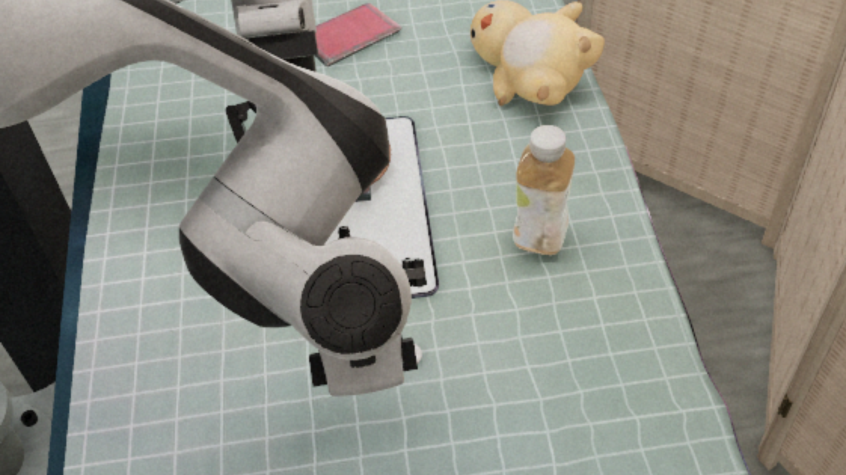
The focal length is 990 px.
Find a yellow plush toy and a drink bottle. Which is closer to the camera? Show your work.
Yellow plush toy: at (548, 71), depth ~ 129.6 cm
Drink bottle: at (548, 201), depth ~ 111.0 cm
Compare the depths: 111.0 < 129.6
Closer to the camera: drink bottle
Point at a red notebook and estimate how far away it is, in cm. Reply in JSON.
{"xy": [368, 30], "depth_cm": 145.1}
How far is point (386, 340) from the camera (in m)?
0.691
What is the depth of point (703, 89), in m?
1.934
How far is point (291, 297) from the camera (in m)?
0.674
